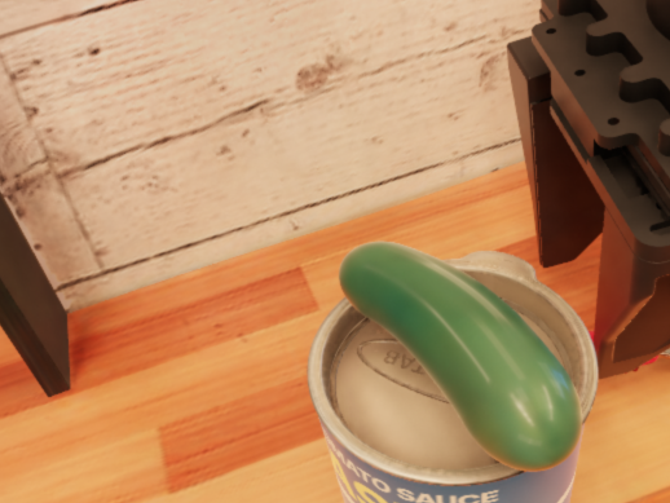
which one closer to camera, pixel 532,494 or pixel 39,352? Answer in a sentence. For pixel 532,494 versus pixel 39,352, closer to the camera is pixel 532,494.
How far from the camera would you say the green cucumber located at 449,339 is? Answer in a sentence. The distance from the camera to the green cucumber located at 449,339 comes out to 0.143 metres.
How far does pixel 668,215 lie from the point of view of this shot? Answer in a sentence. The distance from the camera to pixel 668,215 comes out to 0.155 metres.
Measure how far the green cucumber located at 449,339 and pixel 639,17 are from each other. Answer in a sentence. The straight-line distance between the green cucumber located at 449,339 and pixel 639,17 is 0.094 metres.
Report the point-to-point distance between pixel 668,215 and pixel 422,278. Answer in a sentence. The 3D distance between pixel 668,215 and pixel 422,278 comes to 0.052 metres.
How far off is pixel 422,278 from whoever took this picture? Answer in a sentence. The camera sees pixel 422,278 at a depth of 0.155 metres.
